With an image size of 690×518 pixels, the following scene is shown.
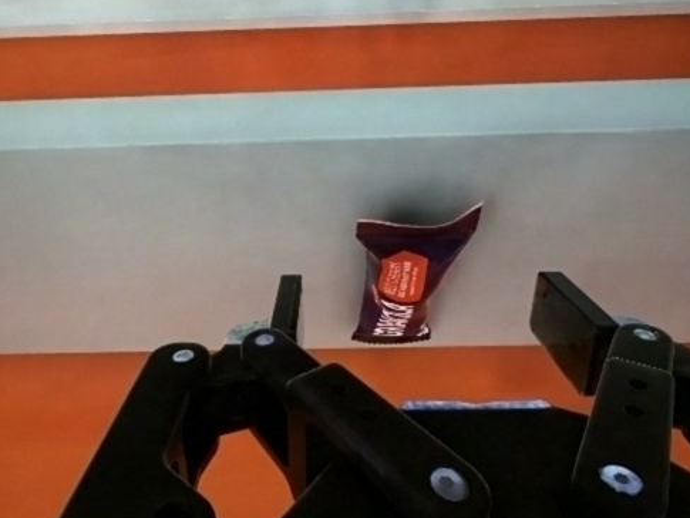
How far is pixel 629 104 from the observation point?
0.614 ft

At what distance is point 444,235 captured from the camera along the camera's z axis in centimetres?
20.4

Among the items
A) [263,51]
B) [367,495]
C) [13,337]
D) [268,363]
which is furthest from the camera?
[263,51]

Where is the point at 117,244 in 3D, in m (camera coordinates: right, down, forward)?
(-0.108, -0.007, 0.227)

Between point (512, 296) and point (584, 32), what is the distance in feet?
1.394

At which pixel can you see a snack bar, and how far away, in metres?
[410,276], 0.219 metres

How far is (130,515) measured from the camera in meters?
0.070

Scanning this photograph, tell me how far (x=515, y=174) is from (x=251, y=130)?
0.340ft

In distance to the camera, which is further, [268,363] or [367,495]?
[268,363]

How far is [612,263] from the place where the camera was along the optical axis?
25.8 cm

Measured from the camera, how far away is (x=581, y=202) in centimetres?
21.4

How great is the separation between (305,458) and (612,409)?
0.187 ft

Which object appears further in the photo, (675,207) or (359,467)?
(675,207)

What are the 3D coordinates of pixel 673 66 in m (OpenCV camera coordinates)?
(0.337, -0.198, 0.531)

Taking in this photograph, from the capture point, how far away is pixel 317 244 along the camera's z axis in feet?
0.763

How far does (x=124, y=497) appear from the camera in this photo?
0.240 ft

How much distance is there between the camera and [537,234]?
0.232m

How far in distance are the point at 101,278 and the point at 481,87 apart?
20.5 cm
